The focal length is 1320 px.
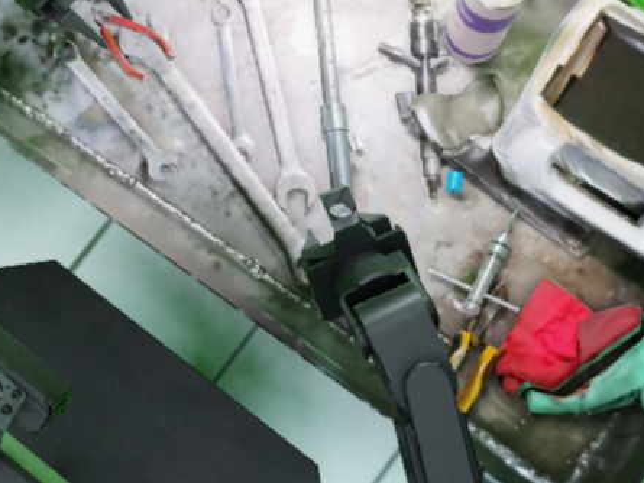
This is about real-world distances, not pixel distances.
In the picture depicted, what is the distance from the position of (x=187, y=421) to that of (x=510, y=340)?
0.629 meters

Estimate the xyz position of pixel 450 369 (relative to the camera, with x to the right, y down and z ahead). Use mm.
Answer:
(112, 112, 1181)

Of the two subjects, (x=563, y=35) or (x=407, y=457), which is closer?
(x=407, y=457)

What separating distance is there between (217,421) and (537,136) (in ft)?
2.358

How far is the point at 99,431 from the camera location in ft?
6.210

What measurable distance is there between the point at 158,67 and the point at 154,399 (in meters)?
0.609

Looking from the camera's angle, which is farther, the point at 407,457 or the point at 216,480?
the point at 216,480

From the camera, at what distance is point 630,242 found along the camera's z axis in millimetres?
1407

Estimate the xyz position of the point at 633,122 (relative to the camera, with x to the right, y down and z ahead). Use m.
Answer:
(0.328, -0.127, 1.414)

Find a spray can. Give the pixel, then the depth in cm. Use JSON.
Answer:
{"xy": [471, 33], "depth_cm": 139.2}

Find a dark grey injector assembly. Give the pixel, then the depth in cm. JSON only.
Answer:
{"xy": [417, 58], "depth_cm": 146.4}

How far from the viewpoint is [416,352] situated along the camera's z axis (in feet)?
3.861

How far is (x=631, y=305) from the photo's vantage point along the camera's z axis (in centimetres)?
143.6

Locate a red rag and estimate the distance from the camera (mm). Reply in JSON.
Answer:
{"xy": [540, 349], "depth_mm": 1427}

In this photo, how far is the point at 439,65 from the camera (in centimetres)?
146.8

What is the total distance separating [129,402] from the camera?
74.82 inches

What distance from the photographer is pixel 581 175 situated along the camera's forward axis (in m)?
1.452

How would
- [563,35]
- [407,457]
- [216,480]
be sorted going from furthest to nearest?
1. [216,480]
2. [563,35]
3. [407,457]

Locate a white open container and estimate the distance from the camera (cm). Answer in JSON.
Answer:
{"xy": [623, 84], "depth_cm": 142.0}

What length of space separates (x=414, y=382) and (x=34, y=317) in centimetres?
90.0

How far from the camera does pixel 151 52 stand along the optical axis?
147.0cm
